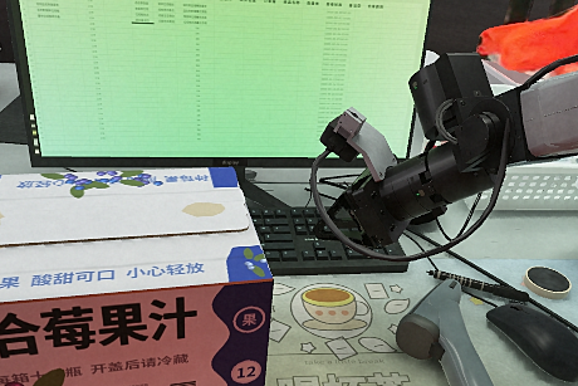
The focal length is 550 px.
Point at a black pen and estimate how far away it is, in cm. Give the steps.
Pixel: (465, 281)
Opposite edges: (426, 272), (528, 298)
Apparent size = sqrt((528 - 426)^2 + (298 - 272)^2) = 105 px
True size: about 13.3 cm
Distance = focal length * true size / apparent size = 550 * 13.3 / 105 = 69.7 cm
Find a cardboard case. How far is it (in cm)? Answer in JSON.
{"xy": [89, 265], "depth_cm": 40.9}
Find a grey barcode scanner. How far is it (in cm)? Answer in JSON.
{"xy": [425, 326], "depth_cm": 59.5}
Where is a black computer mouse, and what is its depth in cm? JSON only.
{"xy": [569, 360], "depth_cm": 60.2}
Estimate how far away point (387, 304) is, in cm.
69.9
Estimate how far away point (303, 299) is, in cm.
69.3
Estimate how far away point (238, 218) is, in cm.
47.8
